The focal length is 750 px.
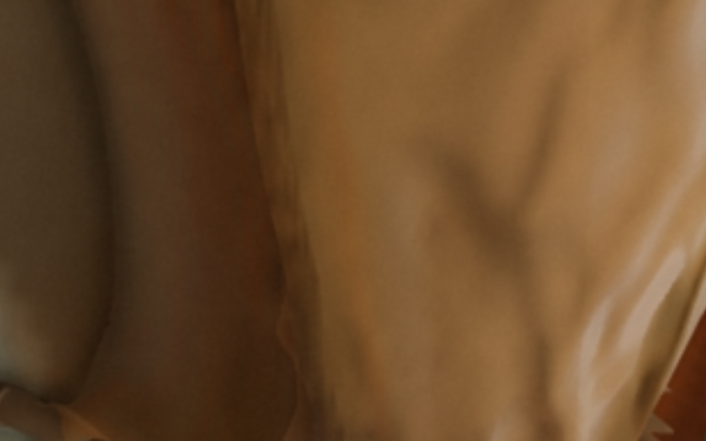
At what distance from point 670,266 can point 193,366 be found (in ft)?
0.323

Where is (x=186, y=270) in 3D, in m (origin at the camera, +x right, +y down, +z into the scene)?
(-0.033, 0.010, 0.146)

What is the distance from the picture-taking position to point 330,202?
0.086 m

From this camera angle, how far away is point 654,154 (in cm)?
14.2

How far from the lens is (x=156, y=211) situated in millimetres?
156

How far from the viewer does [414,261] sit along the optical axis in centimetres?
10.0

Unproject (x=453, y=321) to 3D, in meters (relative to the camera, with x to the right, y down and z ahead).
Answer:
(0.014, 0.014, 0.110)

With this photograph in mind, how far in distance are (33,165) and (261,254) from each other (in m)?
0.095

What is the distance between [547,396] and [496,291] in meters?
0.031

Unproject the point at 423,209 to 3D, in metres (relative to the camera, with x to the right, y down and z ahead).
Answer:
(0.009, -0.001, 0.100)

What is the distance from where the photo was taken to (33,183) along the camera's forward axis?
0.174 meters

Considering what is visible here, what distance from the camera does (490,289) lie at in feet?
0.369

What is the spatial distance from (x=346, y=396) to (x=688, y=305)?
0.111 m

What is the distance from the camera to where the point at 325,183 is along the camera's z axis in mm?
85

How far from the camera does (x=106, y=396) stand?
0.627ft

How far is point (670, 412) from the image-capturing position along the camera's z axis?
19.1 cm
